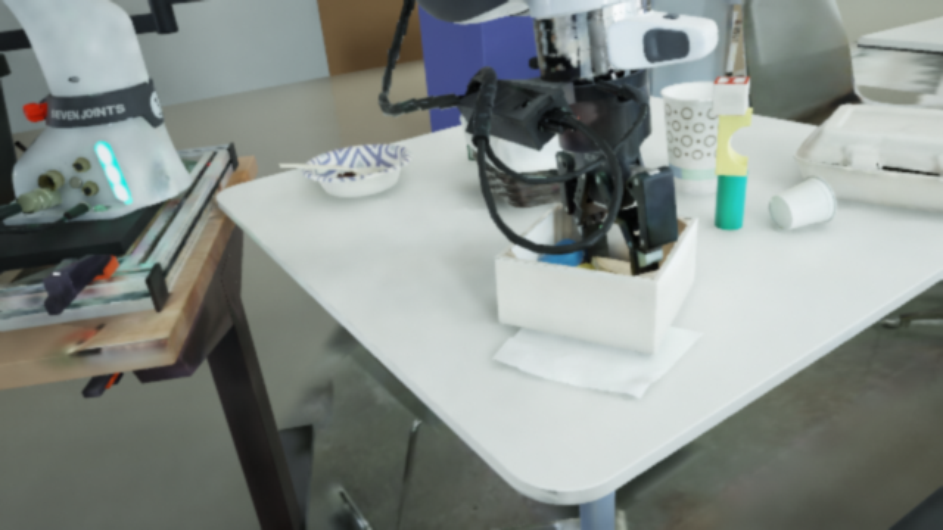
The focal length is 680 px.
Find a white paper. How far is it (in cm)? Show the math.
Location: (588, 358)
Endpoints: (503, 362), (674, 362)
Size in the image = 674 − 503 = 171 px
Actual size ≈ 12.7 cm
Distance = focal length × actual size / size in the image = 680 × 12.7 / 171 = 50.5 cm
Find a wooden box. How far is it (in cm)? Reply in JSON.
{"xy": [598, 311], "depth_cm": 52.4}
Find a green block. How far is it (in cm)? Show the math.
Location: (733, 195)
Endpoints: (727, 229), (732, 175)
Size in the image = √((732 − 727)² + (229 − 175)²) = 54 px
Actual size ≈ 5.8 cm
Distance = focal length × actual size / size in the image = 680 × 5.8 / 54 = 73.0 cm
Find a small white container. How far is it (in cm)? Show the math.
Location: (806, 200)
Endpoints: (793, 187), (811, 223)
Size in the image = √((811 − 793)² + (223 − 187)²) = 40 px
Actual size ≈ 4.1 cm
Distance = focal length × actual size / size in the image = 680 × 4.1 / 40 = 69.7 cm
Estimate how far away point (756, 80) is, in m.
1.876
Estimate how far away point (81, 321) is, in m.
0.700
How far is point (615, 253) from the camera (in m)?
0.641
